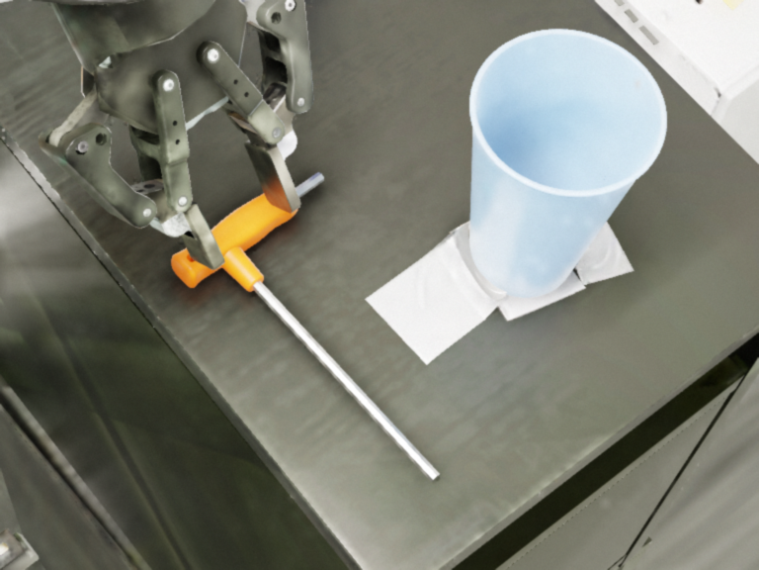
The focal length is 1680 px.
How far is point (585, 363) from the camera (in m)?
0.858
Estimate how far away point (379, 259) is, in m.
0.876
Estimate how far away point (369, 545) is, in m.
0.803
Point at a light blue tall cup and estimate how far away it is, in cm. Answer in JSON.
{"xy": [579, 95], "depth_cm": 81.7}
